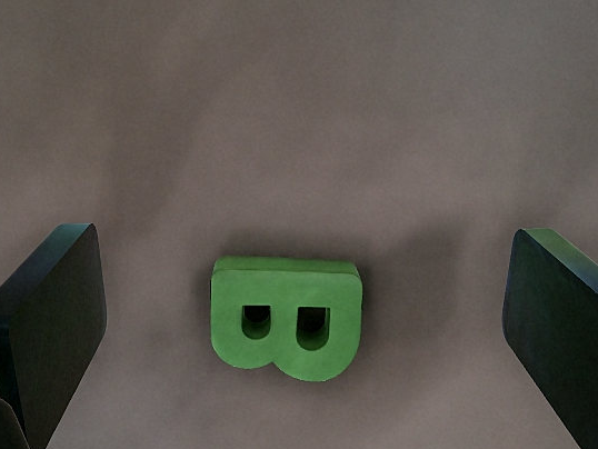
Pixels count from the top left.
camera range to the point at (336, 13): 11.2 centimetres.
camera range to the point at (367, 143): 11.9 centimetres.
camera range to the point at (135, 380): 13.2 centimetres.
